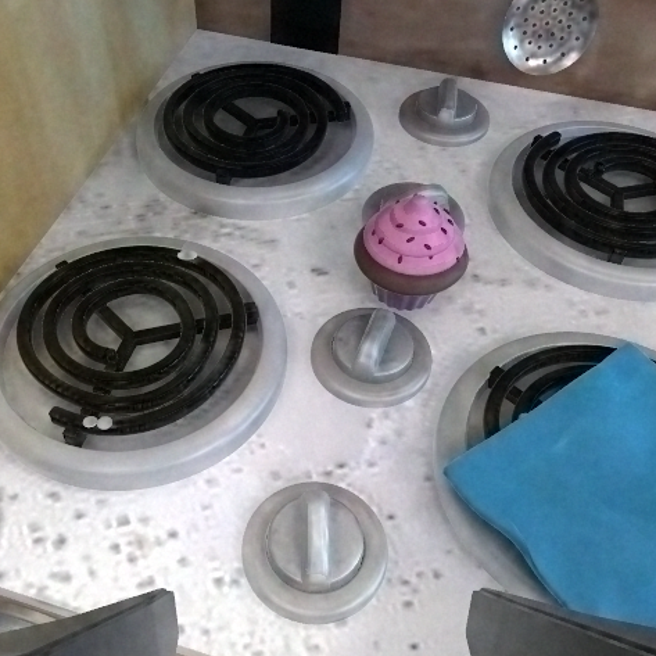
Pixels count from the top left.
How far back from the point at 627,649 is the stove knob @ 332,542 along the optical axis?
0.183 m.
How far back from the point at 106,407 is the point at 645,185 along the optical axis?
0.114 m.
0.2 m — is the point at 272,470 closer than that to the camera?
No.
